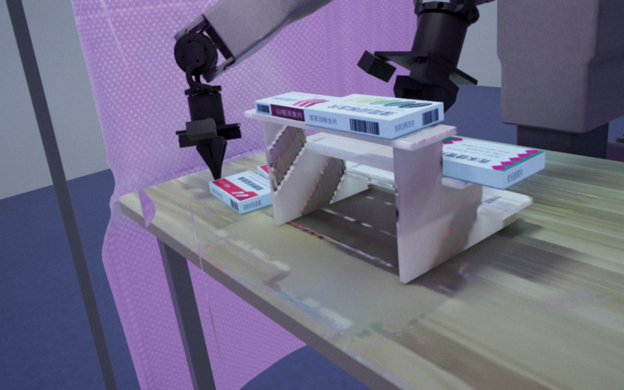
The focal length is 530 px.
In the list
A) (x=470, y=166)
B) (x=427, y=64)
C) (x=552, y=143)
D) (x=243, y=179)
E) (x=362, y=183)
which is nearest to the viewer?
(x=470, y=166)

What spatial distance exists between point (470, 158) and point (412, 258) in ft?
0.40

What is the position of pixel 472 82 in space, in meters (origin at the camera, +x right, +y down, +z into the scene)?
(0.191, -0.134, 0.636)

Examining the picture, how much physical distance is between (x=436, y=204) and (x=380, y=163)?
96 millimetres

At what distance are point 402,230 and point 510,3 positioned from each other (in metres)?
0.59

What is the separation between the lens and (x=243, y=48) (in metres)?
0.87

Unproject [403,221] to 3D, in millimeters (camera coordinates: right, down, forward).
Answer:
(93, 27, 545)

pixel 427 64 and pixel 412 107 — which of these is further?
pixel 427 64

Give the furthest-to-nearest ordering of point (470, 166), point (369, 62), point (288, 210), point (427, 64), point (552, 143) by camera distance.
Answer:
point (552, 143) > point (288, 210) > point (369, 62) > point (427, 64) > point (470, 166)

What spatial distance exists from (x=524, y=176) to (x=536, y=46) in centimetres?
48.6

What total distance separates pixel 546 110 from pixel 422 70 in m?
0.47

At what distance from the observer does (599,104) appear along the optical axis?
2.986 feet

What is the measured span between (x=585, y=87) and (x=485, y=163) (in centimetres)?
46.3

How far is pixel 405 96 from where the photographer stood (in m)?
0.64

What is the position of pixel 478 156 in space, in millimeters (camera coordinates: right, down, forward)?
(174, -40, 556)

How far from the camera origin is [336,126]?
0.56 meters

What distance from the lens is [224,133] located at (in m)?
0.93

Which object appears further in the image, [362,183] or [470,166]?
[362,183]

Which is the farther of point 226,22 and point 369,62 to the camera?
point 226,22

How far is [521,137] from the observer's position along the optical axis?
1.02 meters

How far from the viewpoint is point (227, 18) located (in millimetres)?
865

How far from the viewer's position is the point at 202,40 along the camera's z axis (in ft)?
2.82

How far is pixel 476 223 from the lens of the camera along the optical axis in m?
0.63
